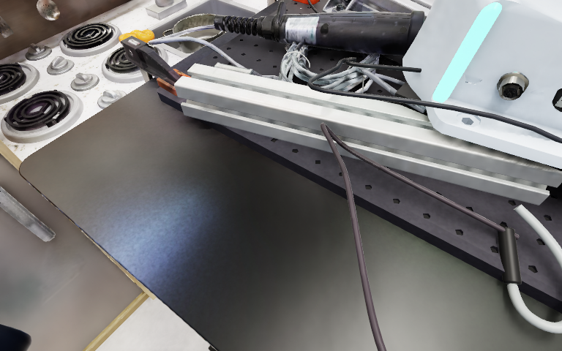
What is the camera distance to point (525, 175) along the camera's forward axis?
0.24m

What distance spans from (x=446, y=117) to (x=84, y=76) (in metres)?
0.66

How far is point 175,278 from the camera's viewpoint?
25.0 cm

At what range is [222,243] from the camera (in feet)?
0.87

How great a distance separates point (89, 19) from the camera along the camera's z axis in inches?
32.77

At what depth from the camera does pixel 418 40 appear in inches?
11.02

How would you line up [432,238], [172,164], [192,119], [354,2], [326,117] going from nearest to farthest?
[432,238]
[326,117]
[172,164]
[192,119]
[354,2]

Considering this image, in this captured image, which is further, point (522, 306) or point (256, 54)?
point (256, 54)

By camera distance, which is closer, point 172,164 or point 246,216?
point 246,216

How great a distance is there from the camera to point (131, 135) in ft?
1.16

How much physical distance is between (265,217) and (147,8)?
0.77 m

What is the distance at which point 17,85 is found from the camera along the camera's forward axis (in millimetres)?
644

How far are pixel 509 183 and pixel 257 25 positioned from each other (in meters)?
0.32

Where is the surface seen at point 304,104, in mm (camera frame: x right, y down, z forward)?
(21, -63, 292)

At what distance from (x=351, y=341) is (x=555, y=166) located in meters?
0.18

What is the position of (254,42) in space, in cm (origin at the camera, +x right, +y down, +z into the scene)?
(-3.6, -17.8, 43.8)

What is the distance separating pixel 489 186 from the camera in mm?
265
